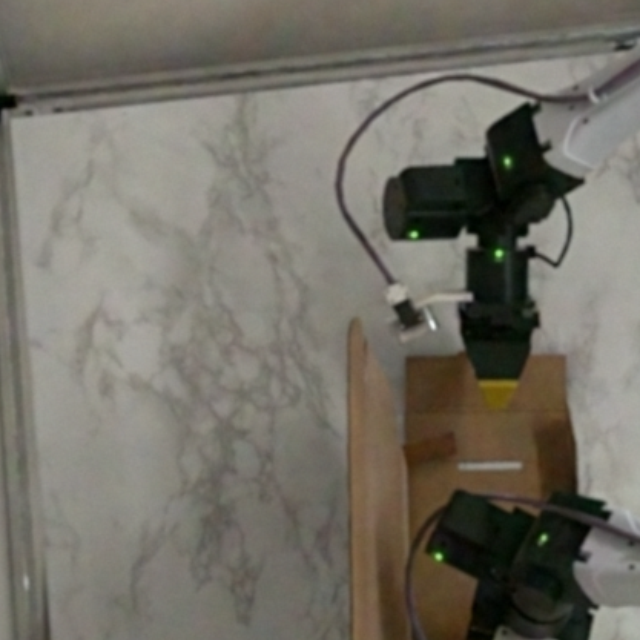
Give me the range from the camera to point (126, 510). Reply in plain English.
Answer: That's 1.95 m.
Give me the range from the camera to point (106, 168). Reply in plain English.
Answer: That's 2.11 m.
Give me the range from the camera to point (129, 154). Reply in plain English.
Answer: That's 2.12 m.
